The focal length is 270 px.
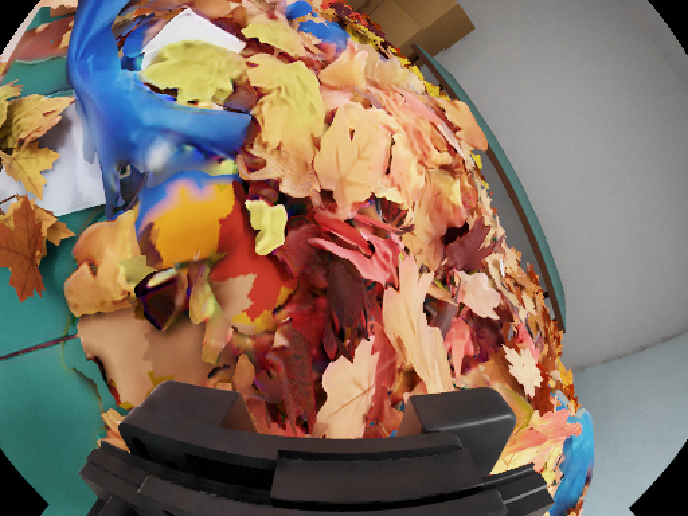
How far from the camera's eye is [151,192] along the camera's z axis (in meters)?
0.136

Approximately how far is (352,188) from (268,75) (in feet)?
0.427

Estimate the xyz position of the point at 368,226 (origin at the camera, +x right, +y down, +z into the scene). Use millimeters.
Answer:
(22, -28, 241)

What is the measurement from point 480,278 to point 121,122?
0.423 meters

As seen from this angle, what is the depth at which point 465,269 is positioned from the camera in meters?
0.360

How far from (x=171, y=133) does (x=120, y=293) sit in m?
0.104

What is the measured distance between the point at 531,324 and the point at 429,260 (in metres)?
0.433

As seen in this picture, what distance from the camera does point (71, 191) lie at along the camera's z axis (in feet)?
0.451

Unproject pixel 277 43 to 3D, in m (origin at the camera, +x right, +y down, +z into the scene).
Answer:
(-0.073, -0.236, 0.233)

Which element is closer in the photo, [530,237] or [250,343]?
[250,343]

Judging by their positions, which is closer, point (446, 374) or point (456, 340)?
point (446, 374)

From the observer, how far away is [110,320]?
129 millimetres

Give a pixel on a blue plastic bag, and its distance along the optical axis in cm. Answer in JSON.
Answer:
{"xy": [182, 137], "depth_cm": 13.9}

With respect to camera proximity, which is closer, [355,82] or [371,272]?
[371,272]

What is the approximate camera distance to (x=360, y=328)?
0.163 metres

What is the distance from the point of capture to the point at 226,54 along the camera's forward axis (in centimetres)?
18.5

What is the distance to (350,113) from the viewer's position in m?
0.263

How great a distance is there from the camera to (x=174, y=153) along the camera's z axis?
13.7 cm
